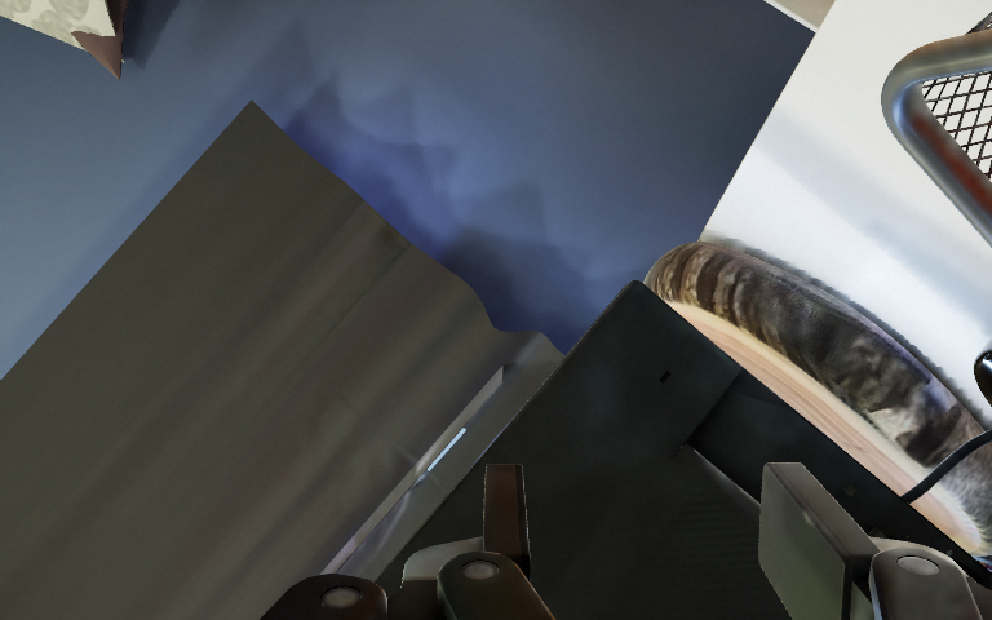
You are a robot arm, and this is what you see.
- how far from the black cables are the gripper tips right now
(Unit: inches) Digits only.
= 16.8
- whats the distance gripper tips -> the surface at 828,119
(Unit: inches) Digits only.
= 12.3
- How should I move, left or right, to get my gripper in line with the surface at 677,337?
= right
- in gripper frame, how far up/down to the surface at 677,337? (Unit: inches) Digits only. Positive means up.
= -1.7
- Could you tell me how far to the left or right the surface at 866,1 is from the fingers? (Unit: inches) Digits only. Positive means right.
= 4.4
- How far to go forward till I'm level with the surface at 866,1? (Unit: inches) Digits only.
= 7.3
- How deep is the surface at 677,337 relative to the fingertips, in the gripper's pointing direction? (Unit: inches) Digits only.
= 12.2
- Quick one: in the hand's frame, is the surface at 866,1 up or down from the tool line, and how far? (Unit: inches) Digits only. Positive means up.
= 4.7
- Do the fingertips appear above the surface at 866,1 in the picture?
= no
